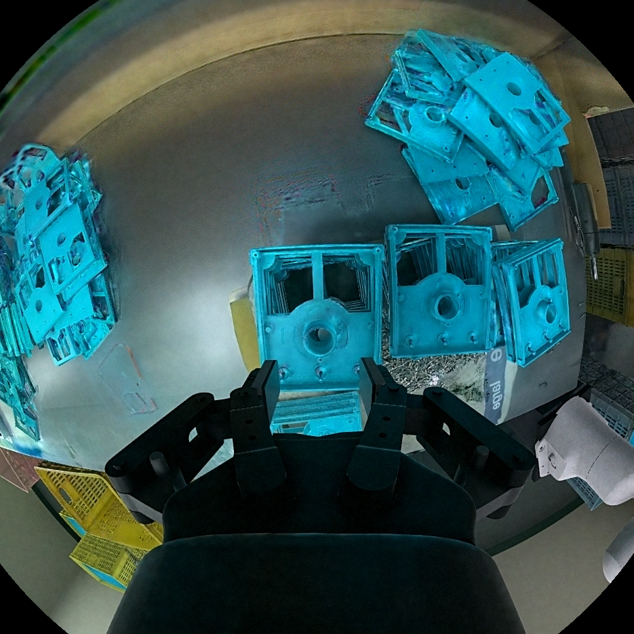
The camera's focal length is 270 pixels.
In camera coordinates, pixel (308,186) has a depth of 0.305 m.
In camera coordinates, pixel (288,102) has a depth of 0.277 m.
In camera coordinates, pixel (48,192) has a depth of 0.235 m.
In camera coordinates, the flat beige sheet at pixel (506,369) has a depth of 0.338 m.
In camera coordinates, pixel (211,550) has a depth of 0.022 m.
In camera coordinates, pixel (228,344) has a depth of 0.351 m.
